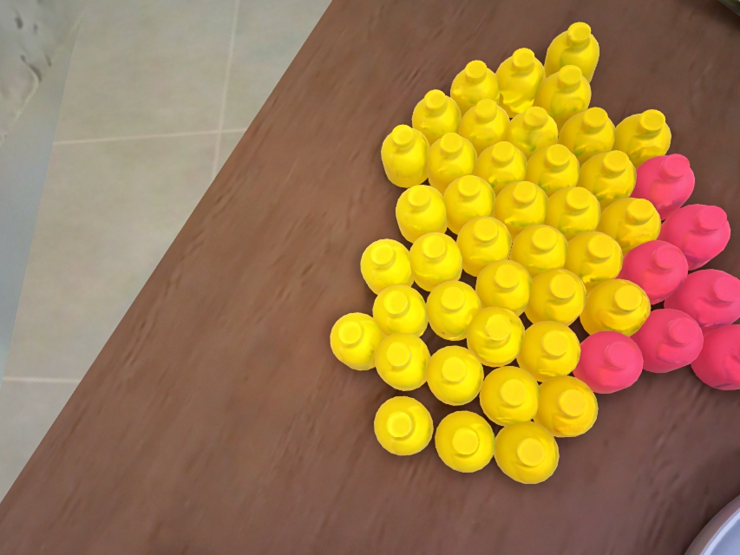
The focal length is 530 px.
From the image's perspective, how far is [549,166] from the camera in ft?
0.892

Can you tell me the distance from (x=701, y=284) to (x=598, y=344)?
54 millimetres

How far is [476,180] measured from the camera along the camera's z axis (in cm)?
27.2

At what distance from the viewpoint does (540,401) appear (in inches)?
9.78

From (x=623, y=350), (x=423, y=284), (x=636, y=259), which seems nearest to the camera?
(x=623, y=350)

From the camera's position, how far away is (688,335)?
23.5cm

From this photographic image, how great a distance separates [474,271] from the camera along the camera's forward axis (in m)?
0.287

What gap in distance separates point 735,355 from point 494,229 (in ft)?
0.379

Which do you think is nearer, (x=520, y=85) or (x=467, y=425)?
(x=467, y=425)

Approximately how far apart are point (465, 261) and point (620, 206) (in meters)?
0.078

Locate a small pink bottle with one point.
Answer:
(675, 341)

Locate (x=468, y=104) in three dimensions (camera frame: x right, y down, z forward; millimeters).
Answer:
(56, -97, 302)

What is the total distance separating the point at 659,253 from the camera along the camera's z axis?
247 millimetres

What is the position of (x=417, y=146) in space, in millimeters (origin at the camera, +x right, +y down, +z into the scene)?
(27, -72, 293)

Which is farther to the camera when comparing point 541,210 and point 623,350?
point 541,210

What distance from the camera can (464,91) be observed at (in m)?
0.300

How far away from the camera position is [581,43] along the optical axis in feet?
0.949

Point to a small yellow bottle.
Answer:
[572,405]

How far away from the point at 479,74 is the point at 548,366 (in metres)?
0.158
